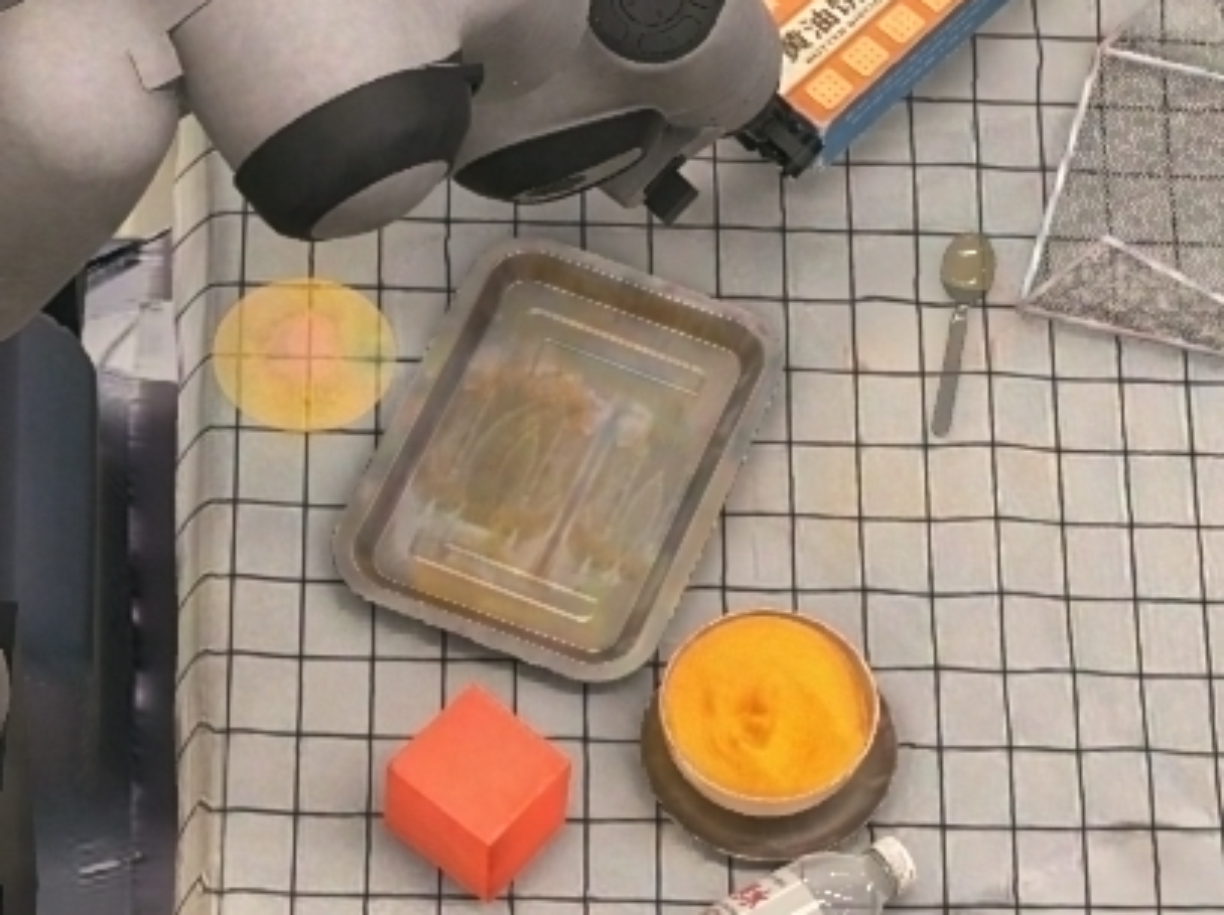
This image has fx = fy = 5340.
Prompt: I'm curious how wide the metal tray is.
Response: 19 centimeters

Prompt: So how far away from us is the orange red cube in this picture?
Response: 273 centimeters

